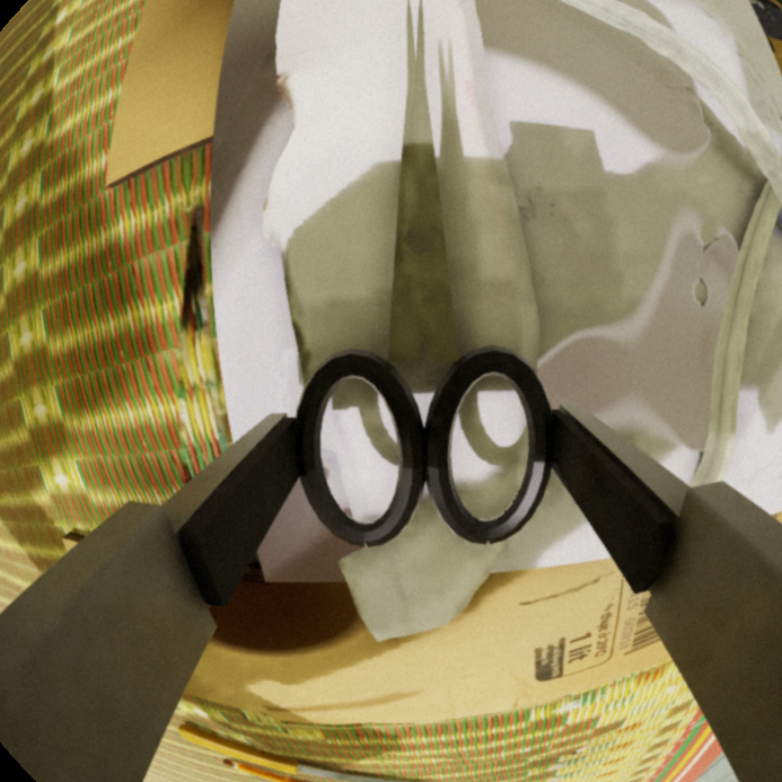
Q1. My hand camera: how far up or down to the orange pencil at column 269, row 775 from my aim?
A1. 0.332 m down

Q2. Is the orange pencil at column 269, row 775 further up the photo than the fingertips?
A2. no

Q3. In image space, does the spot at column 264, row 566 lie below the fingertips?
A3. yes

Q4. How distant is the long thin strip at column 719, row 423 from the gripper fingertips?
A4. 0.101 m

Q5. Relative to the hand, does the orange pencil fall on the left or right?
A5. left

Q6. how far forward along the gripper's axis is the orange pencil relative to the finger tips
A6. 0.015 m

